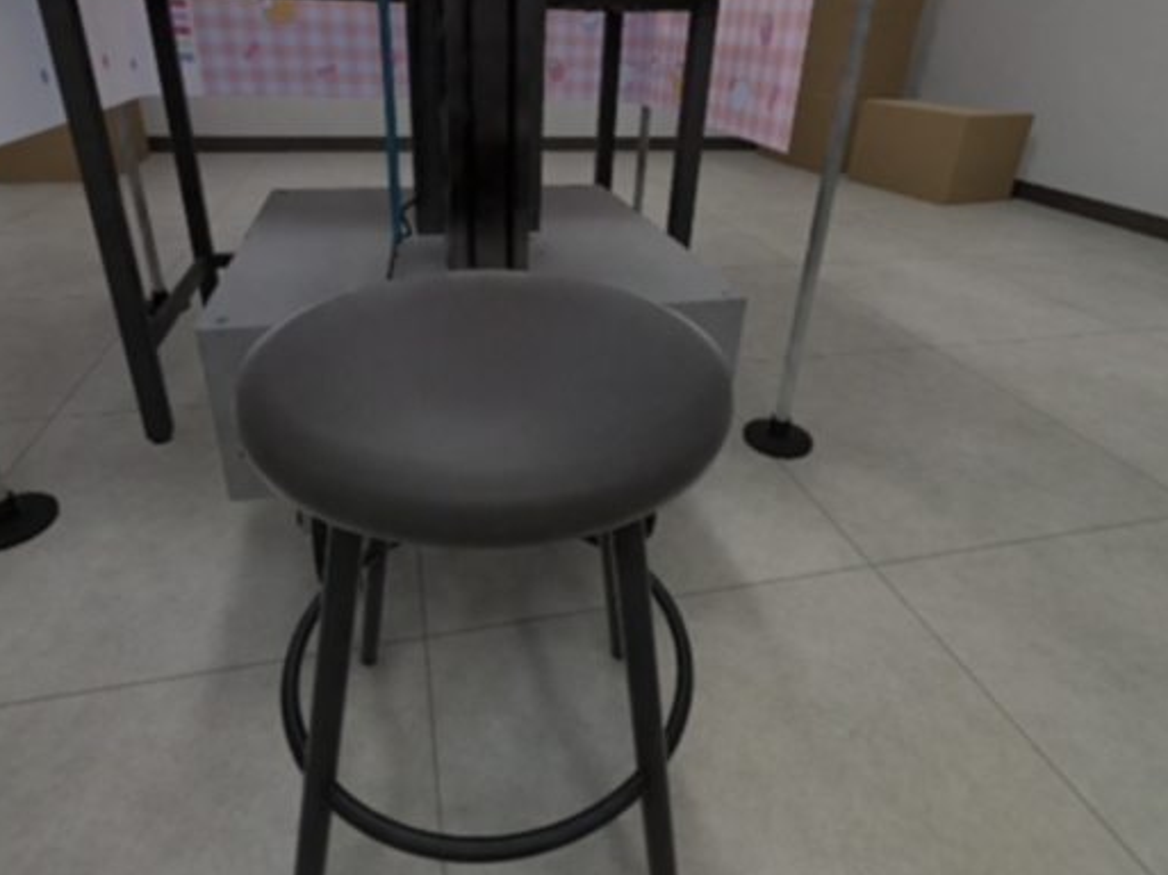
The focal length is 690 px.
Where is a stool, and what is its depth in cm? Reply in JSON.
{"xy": [517, 424], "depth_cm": 36.2}
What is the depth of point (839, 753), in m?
0.69
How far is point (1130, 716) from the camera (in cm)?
74.2
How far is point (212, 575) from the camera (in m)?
0.88
